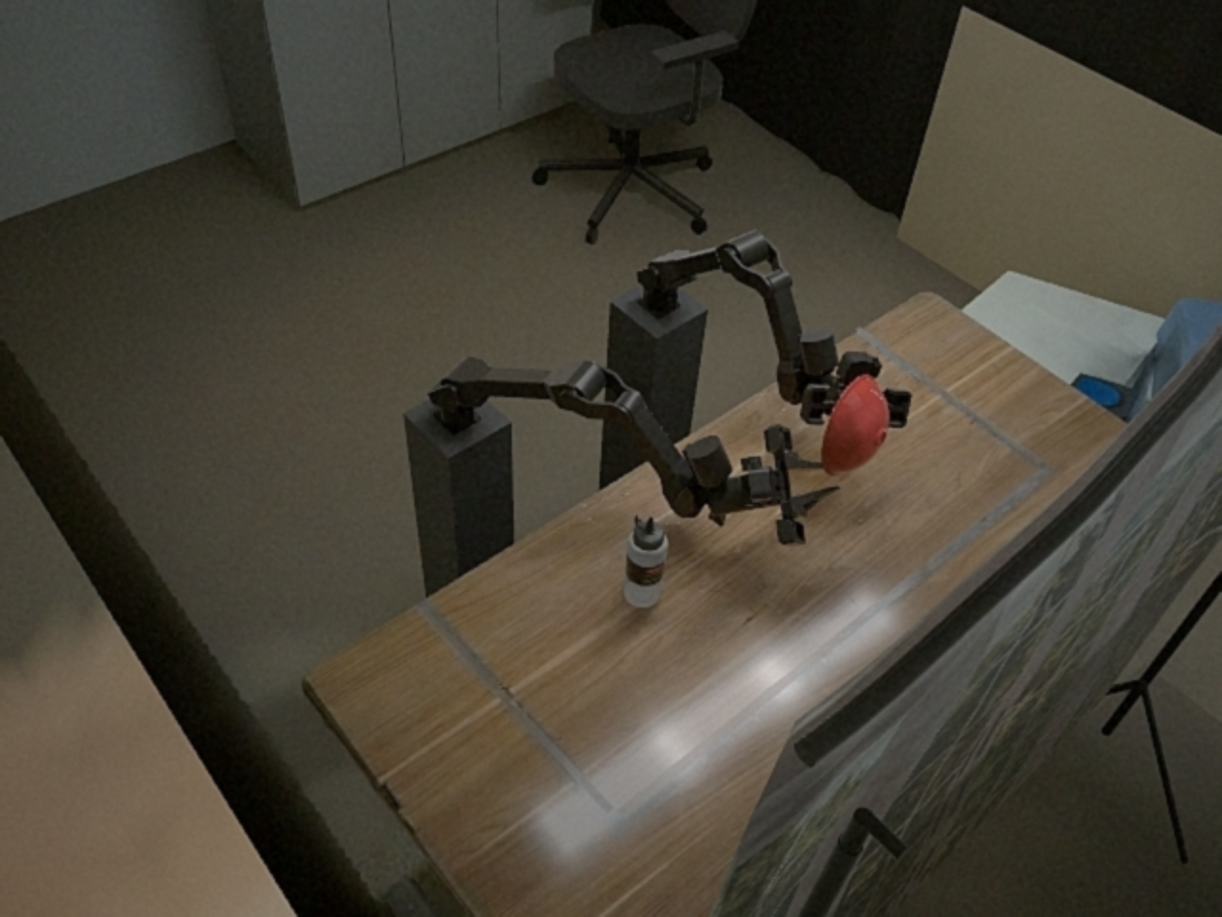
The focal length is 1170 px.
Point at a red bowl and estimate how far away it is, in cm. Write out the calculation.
Location: (862, 421)
Endpoints: (842, 473), (874, 378)
Size in pixels = √((874 - 842)² + (473 - 378)²) = 100 px
Physical size ≈ 15.5 cm
Depth = focal length × physical size / size in pixels = 1170 × 15.5 / 100 = 181.3 cm
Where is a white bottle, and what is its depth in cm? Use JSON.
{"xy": [653, 549], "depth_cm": 176.4}
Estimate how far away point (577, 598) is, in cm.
187.7
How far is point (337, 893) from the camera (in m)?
2.42
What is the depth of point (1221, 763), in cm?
271.0
